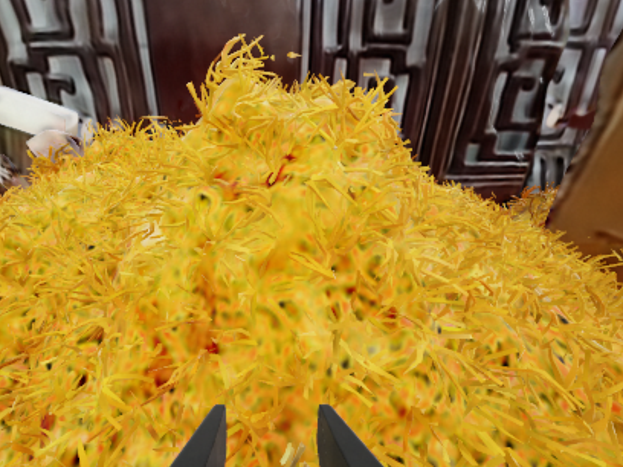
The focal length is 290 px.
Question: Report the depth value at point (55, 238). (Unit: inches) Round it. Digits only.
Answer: 6

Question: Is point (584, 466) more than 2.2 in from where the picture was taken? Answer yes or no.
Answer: Yes

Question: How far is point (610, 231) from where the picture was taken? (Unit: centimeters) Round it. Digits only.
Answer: 31

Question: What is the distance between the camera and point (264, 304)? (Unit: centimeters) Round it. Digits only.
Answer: 10

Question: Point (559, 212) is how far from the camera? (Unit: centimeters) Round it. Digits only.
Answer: 35

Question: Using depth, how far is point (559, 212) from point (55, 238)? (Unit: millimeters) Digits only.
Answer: 452

